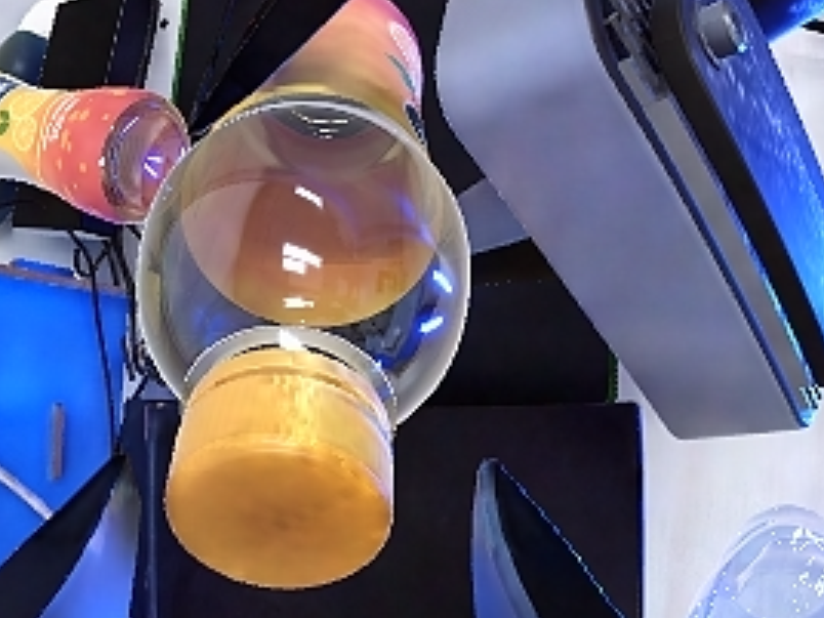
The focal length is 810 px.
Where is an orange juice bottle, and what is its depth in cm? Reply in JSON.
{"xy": [379, 256], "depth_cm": 12.5}
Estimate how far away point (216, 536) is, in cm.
10.1
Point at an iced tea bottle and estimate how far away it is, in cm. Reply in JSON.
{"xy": [109, 179], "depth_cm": 36.8}
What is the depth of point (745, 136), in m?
0.076
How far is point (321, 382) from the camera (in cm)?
10.4
